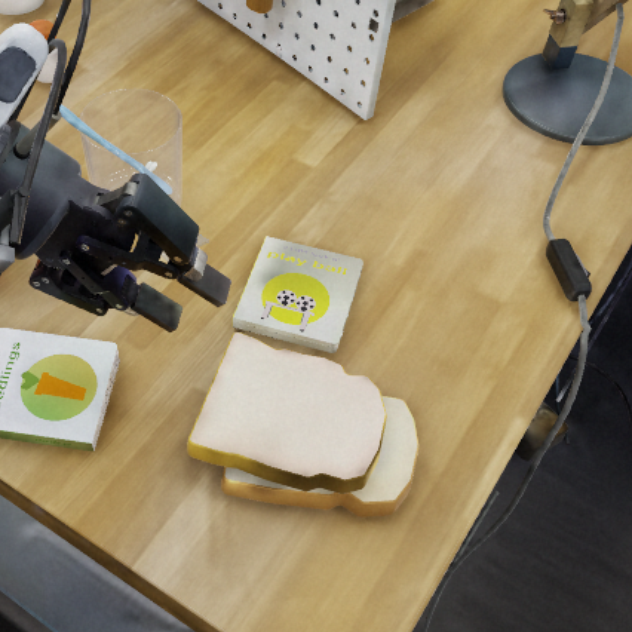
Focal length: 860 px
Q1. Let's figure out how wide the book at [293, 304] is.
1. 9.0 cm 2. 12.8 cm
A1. 1. 9.0 cm

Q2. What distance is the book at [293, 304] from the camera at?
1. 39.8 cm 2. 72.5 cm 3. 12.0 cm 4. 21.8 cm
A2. 2. 72.5 cm

